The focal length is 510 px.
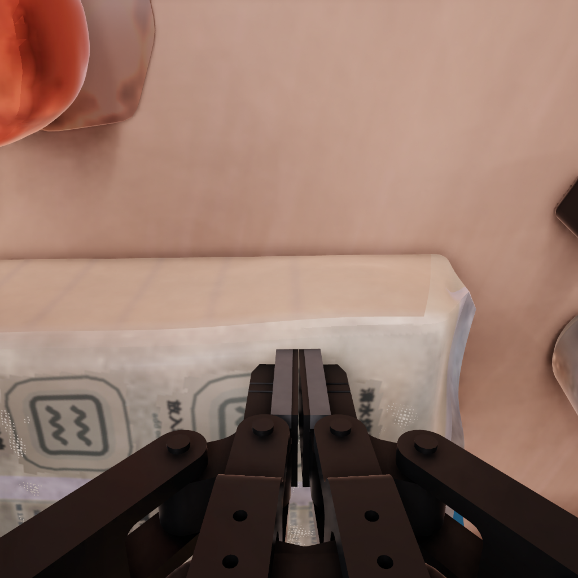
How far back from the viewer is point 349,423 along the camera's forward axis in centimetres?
11.6

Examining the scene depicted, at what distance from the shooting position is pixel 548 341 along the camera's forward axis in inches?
9.67

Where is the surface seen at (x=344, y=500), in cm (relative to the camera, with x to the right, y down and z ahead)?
(1.0, 3.7, 9.0)

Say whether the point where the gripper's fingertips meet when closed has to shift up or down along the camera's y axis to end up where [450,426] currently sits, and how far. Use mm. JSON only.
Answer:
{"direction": "down", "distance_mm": 25}

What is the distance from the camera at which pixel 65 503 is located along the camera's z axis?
0.314ft

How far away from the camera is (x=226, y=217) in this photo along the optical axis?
20.8 cm

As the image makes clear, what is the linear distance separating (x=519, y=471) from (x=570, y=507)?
0.056 m

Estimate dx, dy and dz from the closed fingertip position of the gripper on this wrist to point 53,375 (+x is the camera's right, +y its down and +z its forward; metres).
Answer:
(-0.075, -0.003, 0.001)

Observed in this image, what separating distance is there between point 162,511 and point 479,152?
163 mm

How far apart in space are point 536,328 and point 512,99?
11.0 cm

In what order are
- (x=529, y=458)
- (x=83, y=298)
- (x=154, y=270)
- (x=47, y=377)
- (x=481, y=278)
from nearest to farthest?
(x=47, y=377) < (x=83, y=298) < (x=154, y=270) < (x=481, y=278) < (x=529, y=458)

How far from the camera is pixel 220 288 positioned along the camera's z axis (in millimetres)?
184

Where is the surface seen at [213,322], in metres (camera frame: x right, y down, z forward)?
(-0.024, 0.010, 0.159)

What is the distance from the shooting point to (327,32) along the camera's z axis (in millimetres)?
170

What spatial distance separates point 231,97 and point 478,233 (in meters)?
0.113

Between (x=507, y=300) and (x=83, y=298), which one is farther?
(x=507, y=300)

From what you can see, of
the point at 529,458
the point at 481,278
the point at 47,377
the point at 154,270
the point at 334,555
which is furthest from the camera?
the point at 529,458

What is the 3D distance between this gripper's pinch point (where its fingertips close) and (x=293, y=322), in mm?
20

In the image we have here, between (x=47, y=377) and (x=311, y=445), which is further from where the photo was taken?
(x=47, y=377)

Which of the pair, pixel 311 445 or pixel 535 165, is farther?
pixel 535 165

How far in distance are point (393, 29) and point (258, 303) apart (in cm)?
10.2

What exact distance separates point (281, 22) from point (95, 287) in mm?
113

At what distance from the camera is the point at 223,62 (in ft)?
0.575

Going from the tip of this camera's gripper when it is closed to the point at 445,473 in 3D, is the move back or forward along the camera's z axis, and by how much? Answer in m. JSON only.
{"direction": "back", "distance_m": 0.052}

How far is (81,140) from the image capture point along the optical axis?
190 mm

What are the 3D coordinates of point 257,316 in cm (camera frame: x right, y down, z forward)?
(-1.0, 0.9, 16.0)

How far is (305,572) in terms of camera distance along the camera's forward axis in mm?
83
